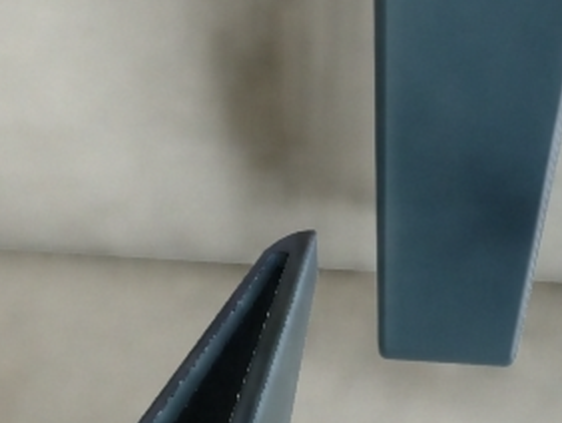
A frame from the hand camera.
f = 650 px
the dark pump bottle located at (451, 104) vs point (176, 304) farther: point (176, 304)
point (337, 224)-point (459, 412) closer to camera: point (459, 412)
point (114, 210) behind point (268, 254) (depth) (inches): 4.6
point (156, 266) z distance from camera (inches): 9.4
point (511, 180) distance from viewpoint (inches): 4.6
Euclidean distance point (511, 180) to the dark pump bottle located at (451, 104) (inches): 0.8
